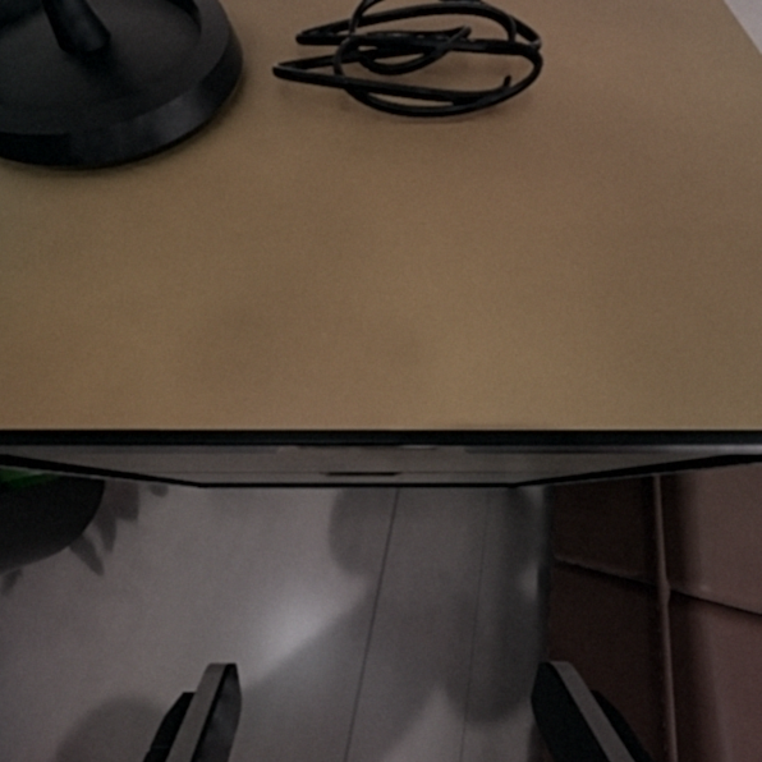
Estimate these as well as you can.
wrist-cam TCP alignment to the surface at <735, 398>:
Right by 0.141 m, then up by 0.070 m
wrist frame vert delta from the gripper's centerline to the surface at <756, 106>:
Up by 0.218 m
the surface at <756, 106> horizontal side vs hand:
Right
the surface at <417, 518> distance (gripper tips):
0.392 m
end effector to the surface at <735, 398> axial:
0.049 m
the surface at <756, 106> depth from viewpoint:
0.173 m
